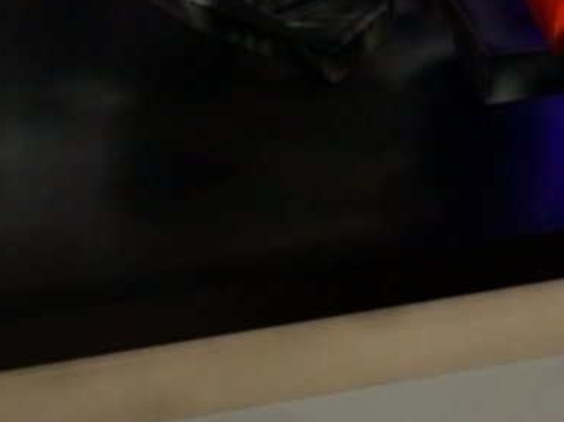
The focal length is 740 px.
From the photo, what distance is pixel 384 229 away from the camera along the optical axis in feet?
0.44

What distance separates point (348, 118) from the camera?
0.17 metres

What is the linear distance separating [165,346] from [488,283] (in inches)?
2.76

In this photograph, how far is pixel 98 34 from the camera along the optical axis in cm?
21.6

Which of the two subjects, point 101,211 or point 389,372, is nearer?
point 389,372

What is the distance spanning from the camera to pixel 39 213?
15.4cm

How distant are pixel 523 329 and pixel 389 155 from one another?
7.6 centimetres

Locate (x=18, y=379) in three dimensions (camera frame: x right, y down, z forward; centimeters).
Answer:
(-2.9, 1.9, 8.7)

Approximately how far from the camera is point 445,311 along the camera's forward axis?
8.5 centimetres

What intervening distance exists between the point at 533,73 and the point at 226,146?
6.9 cm

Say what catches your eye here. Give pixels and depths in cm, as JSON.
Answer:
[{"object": "bracket", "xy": [354, 28], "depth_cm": 17.8}]

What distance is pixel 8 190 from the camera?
0.16 metres

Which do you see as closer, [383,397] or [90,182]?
[383,397]

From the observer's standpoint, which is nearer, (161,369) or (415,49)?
(161,369)

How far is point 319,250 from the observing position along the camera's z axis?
0.438 feet

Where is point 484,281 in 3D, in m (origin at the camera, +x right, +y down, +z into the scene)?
(0.038, 0.013, 0.135)

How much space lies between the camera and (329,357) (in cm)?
8.3

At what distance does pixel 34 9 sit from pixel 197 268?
13.9cm
